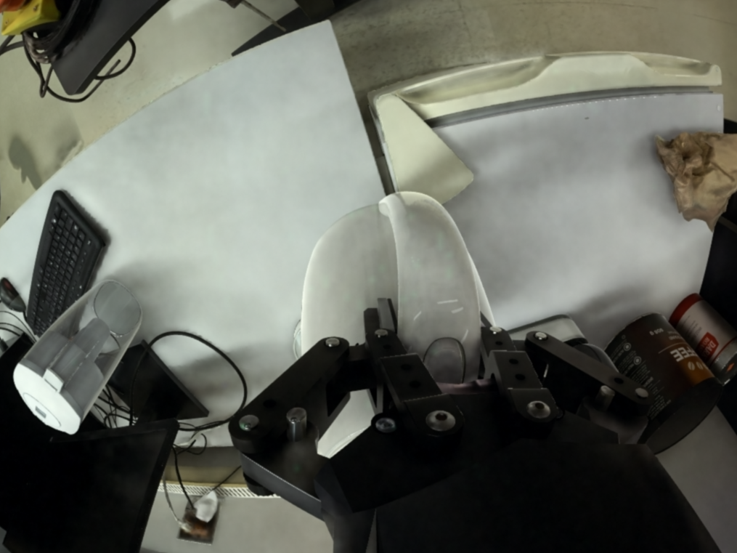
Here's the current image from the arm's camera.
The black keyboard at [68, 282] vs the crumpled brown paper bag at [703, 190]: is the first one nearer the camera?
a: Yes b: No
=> b
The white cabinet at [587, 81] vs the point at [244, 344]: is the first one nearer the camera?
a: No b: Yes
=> b
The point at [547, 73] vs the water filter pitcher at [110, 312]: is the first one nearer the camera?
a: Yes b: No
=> a
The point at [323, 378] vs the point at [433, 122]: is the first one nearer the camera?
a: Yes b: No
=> a
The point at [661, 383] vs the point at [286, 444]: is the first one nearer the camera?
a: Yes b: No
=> b
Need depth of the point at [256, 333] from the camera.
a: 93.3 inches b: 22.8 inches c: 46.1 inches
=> b
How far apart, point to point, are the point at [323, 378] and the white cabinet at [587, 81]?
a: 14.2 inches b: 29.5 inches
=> a
